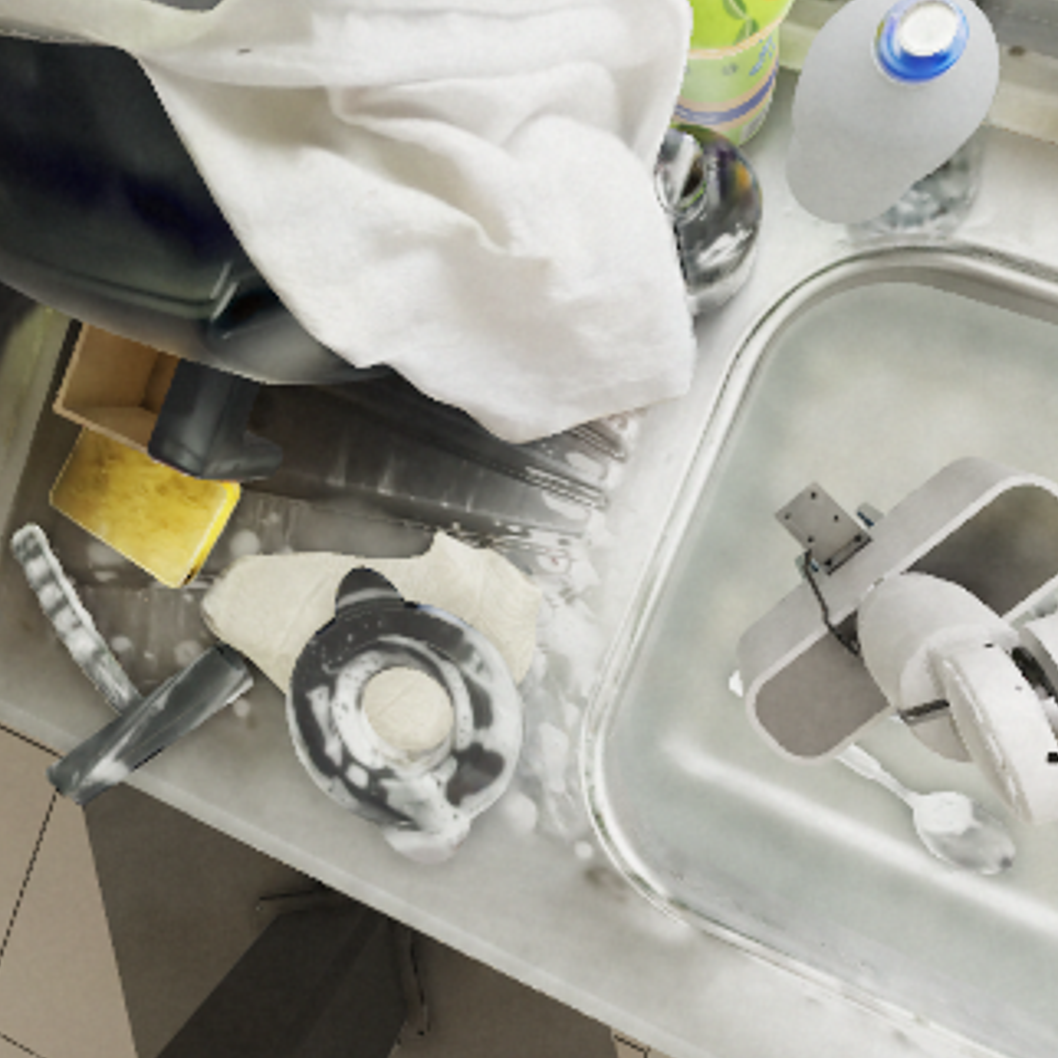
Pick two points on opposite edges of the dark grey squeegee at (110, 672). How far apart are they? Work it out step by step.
Real size ≈ 16.0 cm
Edge pixels: (13, 535), (165, 748)
Size in pixels = √((165 - 13)² + (748 - 535)²) = 262 px
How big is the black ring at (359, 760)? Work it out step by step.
Real size ≈ 13.4 cm
Edge pixels: (296, 659), (511, 781)
Size in pixels = √((511 - 296)² + (781 - 659)²) = 247 px
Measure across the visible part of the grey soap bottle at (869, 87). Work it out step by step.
Real size ≈ 6.4 cm
Edge pixels: (818, 36), (942, 160)
Size in pixels = √((942 - 818)² + (160 - 36)²) = 175 px
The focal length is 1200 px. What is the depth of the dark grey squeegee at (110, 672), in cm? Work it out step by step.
Depth = focal length · real size / size in pixels = 1200 · 16.0 / 262 = 73.3 cm
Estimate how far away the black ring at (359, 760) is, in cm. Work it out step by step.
Depth = focal length · real size / size in pixels = 1200 · 13.4 / 247 = 65.1 cm
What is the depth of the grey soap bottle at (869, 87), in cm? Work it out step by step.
Depth = focal length · real size / size in pixels = 1200 · 6.4 / 175 = 43.9 cm
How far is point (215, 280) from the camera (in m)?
0.387
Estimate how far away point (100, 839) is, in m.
1.433
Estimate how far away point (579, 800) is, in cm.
65.7
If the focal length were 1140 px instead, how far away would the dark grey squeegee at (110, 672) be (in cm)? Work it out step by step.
Depth = focal length · real size / size in pixels = 1140 · 16.0 / 262 = 69.6 cm
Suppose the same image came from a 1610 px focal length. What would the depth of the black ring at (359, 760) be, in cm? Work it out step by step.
Depth = focal length · real size / size in pixels = 1610 · 13.4 / 247 = 87.3 cm
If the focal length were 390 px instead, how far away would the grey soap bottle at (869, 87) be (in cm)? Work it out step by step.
Depth = focal length · real size / size in pixels = 390 · 6.4 / 175 = 14.3 cm
